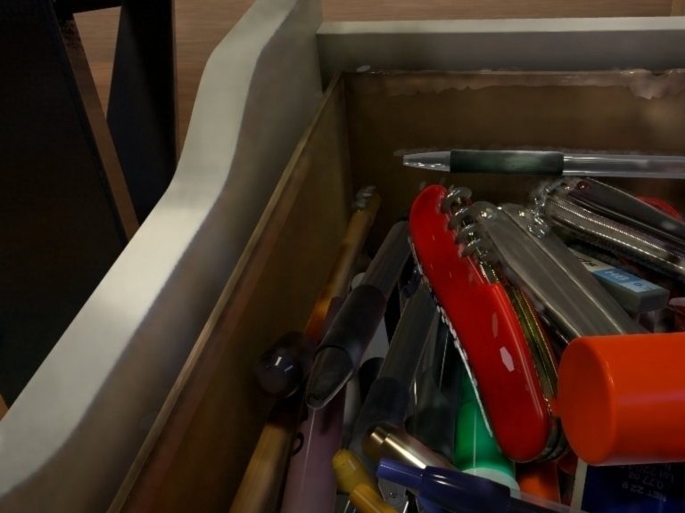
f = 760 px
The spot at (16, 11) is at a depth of 0.329 m.
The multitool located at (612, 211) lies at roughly 0.238 m from the camera.
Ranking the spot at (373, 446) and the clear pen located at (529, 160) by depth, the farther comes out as the clear pen located at (529, 160).
